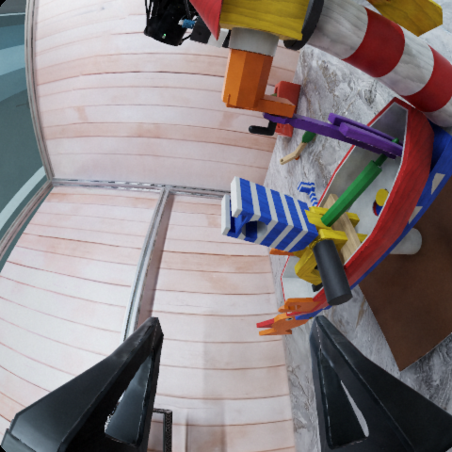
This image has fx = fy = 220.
where's the dark cylinder from the tool tip, lateral vertical and depth
I need it in inches. Right 2.3 in, then up 0.1 in, then forward 0.8 in
how far is the lighthouse in front of gripper along the direction its pointing
I need it in inches. 0.8 in
Give the along-axis distance from the fingertip plane to the wooden stick. I need it in inches. 16.0 in
Move the end effector until it points at the orange block — how far in each direction, sideways and vertical (inches)? Right 0.2 in, then up 4.2 in
How far left or right of the fingertips is the lighthouse (inches)? Right 2.3 in
Would a 3 in advance of the TCP along its approach vector fall short of the orange block? Answer yes or no. No
As seen by the hand camera, should the hand move up or down to line up on the wooden stick? Up
